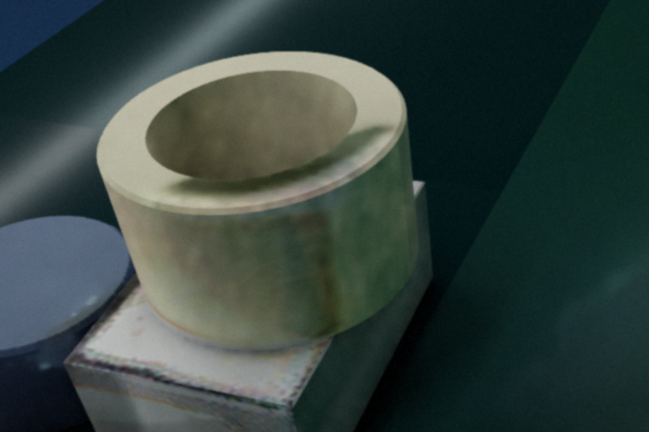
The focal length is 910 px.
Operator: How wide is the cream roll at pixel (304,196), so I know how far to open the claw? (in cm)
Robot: about 10.1cm
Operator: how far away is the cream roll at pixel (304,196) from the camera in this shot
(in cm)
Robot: about 28.3cm
